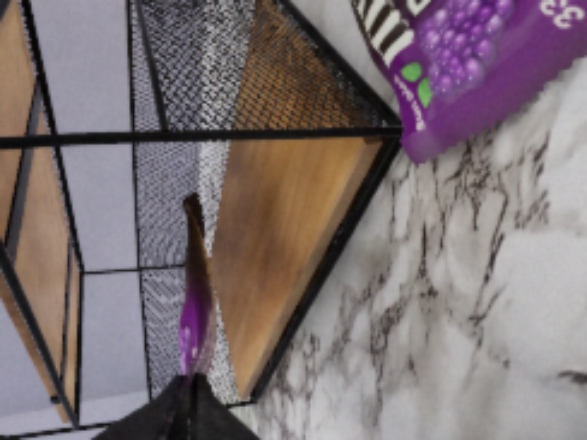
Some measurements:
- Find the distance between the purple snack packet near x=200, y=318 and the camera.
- Around 151 mm.
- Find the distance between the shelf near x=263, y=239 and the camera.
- Around 269 mm.
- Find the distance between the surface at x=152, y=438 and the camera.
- Around 93 mm.
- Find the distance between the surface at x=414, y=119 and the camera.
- Around 142 mm.
